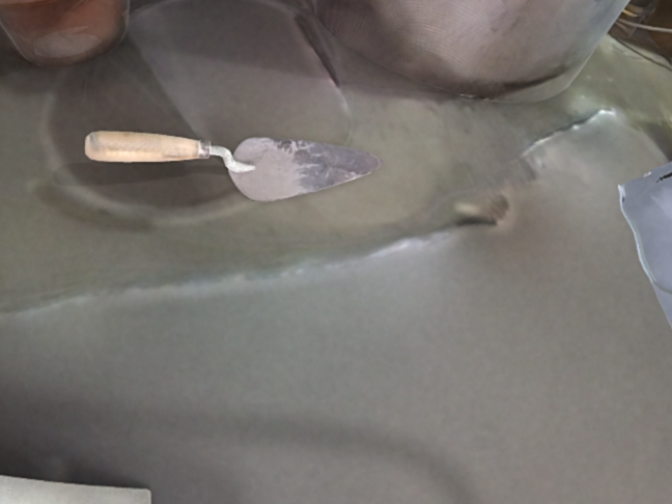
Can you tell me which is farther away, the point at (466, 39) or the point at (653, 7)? the point at (653, 7)
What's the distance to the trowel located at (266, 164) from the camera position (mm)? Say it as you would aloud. five hundred ninety-two millimetres
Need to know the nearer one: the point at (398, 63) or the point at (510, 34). the point at (510, 34)
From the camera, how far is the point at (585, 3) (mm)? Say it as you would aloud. five hundred twenty-nine millimetres
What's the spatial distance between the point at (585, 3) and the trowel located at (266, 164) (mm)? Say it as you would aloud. four hundred thirty-one millimetres
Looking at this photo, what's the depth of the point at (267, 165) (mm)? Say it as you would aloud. five hundred ninety-one millimetres
